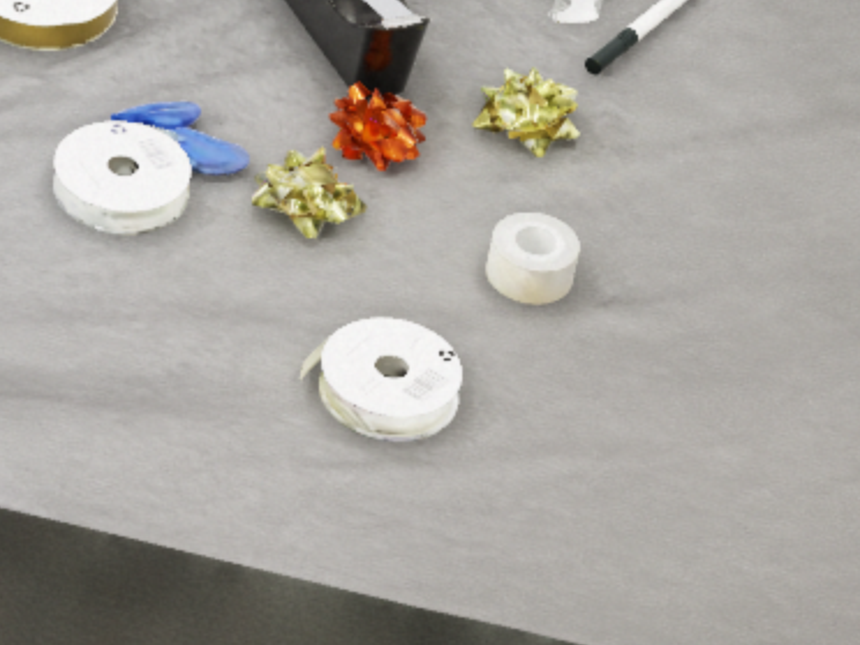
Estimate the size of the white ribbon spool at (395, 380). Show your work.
Actual size ≈ 8.3 cm
Edge pixels: (319, 380), (462, 380)
Apparent size = 462 - 319 = 143 px
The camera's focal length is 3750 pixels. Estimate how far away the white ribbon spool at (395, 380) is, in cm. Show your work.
Distance from the camera = focal length * actual size / apparent size = 3750 * 8.3 / 143 = 217.7 cm
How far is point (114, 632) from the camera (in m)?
2.128
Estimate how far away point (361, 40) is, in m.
2.342
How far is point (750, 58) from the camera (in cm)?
246.9
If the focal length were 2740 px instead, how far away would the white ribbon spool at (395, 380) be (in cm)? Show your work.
Distance from the camera = focal length * actual size / apparent size = 2740 * 8.3 / 143 = 159.0 cm
